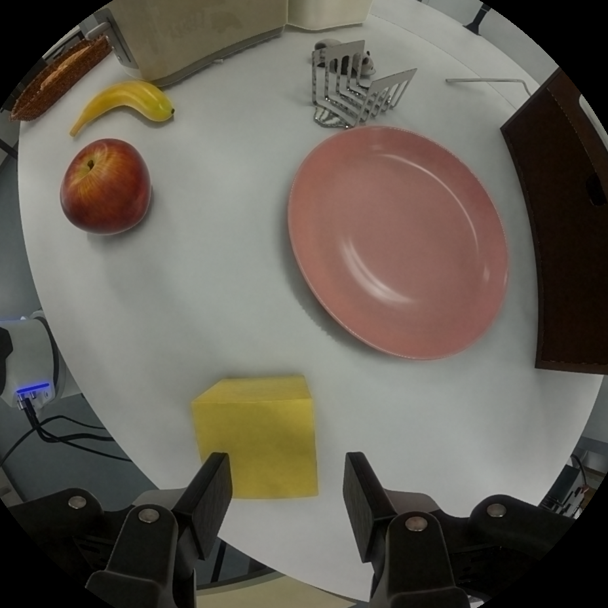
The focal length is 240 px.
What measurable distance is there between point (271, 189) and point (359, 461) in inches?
7.49

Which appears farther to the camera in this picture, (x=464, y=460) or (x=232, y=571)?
(x=232, y=571)

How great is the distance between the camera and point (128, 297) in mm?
166

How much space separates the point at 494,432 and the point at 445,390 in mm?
98

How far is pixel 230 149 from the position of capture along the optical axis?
185 millimetres

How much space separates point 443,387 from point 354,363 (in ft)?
0.277

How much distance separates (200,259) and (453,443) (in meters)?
0.270

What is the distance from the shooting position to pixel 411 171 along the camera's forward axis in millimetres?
188

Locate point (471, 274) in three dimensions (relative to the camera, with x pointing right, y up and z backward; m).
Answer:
(0.149, 0.026, -0.181)

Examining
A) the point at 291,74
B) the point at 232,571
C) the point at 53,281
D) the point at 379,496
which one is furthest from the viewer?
the point at 232,571

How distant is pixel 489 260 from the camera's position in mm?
175

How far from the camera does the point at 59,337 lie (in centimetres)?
15.6

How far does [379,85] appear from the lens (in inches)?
5.46

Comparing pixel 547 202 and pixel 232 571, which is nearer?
pixel 547 202

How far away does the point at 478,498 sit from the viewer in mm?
164

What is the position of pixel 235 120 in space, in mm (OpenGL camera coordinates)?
(-67, 184, -190)

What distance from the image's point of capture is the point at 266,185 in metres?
0.183
